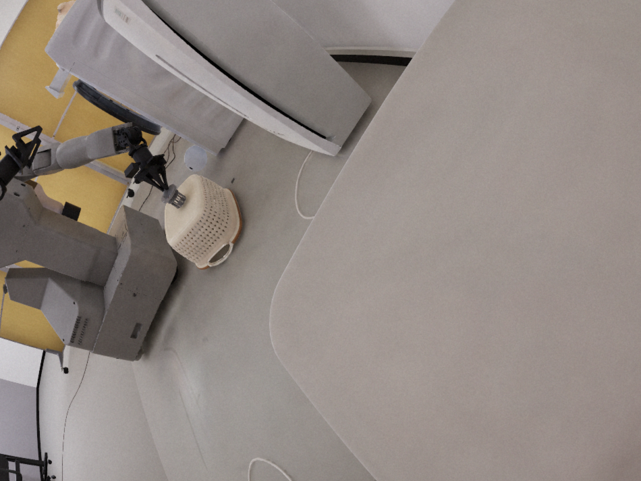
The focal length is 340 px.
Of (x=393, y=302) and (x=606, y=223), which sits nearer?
(x=606, y=223)

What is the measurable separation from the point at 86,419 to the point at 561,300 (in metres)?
2.53

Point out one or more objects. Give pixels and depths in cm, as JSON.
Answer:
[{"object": "white air purifier", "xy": [183, 25], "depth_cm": 49.9}, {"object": "cream laundry basket", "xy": [182, 230], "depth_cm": 93.2}]

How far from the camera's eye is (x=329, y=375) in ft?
0.85

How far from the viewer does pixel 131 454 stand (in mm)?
1087

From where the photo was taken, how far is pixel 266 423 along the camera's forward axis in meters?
0.70

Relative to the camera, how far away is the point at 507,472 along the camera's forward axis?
5.56 inches

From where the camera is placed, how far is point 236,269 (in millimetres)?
974

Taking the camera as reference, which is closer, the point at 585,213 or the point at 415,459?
the point at 585,213

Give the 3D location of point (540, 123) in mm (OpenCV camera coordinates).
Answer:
(147, -79, 182)

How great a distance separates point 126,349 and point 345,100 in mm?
1178

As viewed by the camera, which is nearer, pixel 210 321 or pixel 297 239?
pixel 297 239

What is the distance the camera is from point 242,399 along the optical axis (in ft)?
2.54

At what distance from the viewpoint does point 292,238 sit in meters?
0.86

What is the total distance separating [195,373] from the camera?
0.94 metres

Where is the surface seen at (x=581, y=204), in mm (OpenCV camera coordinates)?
(149, -22, 152)

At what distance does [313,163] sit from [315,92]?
0.23 m

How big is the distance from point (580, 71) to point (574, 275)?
0.488ft
